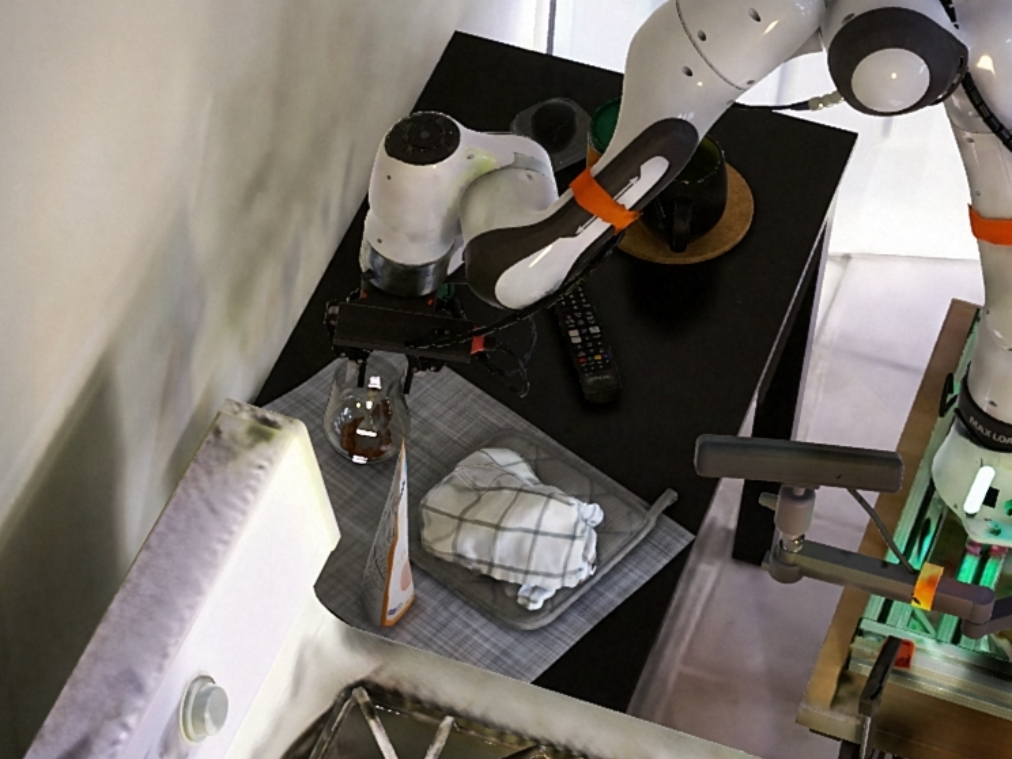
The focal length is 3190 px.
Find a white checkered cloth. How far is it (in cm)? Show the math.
Pixel: (512, 542)
Edges: (436, 485), (595, 569)
Apparent span = √((595 − 436)² + (569 − 485)²) = 180 px
True span ≈ 18.3 cm
Depth = focal length × true span / apparent span = 3190 × 18.3 / 180 = 324.3 cm
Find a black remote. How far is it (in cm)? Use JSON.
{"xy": [595, 376], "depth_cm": 343.9}
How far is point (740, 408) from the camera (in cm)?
343.7
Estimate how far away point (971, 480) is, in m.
3.235
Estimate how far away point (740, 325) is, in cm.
351.8
